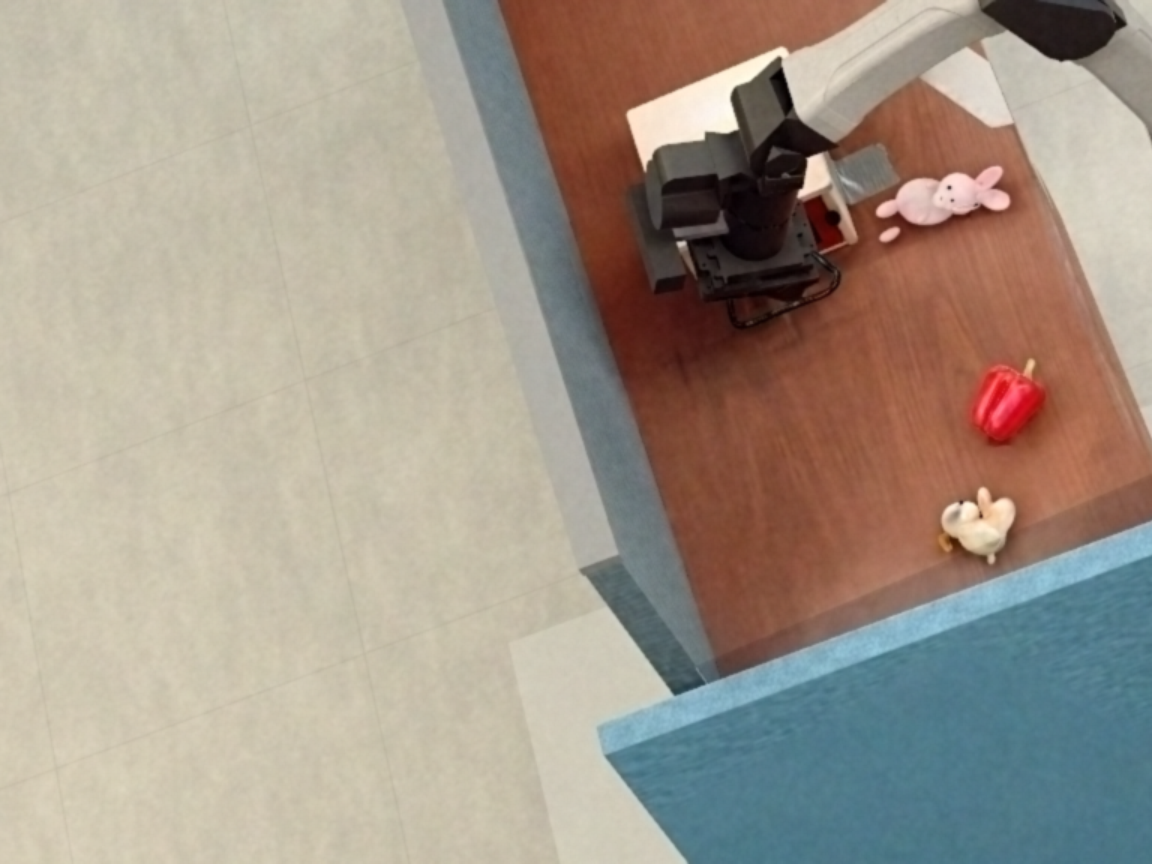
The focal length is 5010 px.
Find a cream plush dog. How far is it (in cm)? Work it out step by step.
Pixel: (966, 519)
Opposite edges: (939, 538), (1012, 502)
Span in the image = √((1012 − 939)² + (538 − 502)²) = 81 px
Real span ≈ 6.7 cm
Distance from the camera = focal length × real span / span in the image = 5010 × 6.7 / 81 = 414.4 cm
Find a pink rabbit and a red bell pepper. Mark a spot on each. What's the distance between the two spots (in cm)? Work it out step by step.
Pink rabbit: at (929, 210), depth ≈ 427.9 cm
Red bell pepper: at (1008, 408), depth ≈ 413.5 cm
Offset across the image ≈ 18.0 cm
Depth offset = 427.9 − 413.5 = 14.4 cm
Distance = √(offset across the image² + depth offset²) = √(18.0² + 14.4²) = 23.1 cm
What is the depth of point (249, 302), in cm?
542.4
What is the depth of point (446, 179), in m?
5.422
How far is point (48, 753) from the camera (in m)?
5.223
